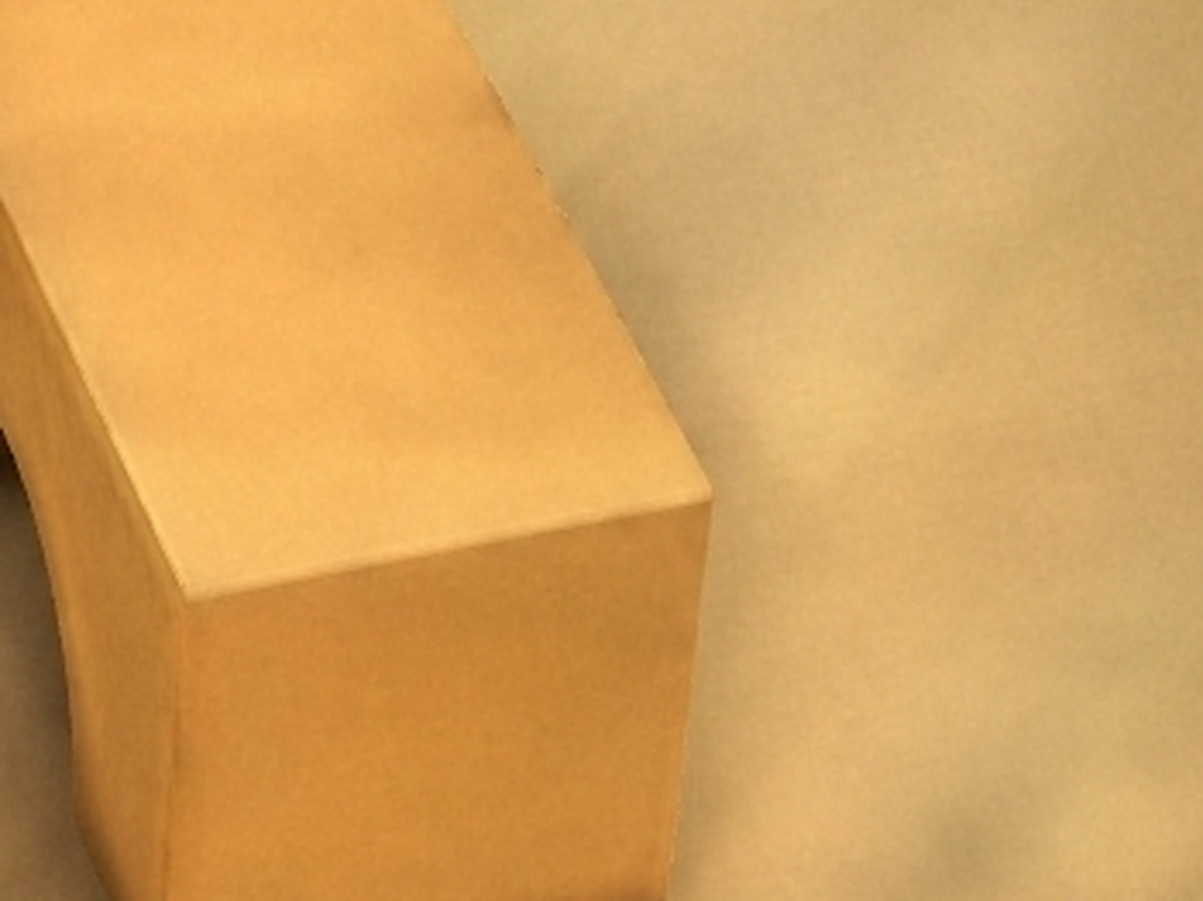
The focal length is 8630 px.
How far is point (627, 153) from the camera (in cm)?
66.1
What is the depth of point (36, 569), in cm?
62.2
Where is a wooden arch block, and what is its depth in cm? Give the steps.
Location: (204, 280)
Edges: (34, 516), (590, 266)
Span in pixels = √((590 − 34)² + (516 − 266)²) = 610 px
True span ≈ 4.2 cm
Distance from the camera = focal length × true span / span in pixels = 8630 × 4.2 / 610 = 59.4 cm
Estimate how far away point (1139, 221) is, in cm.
65.8
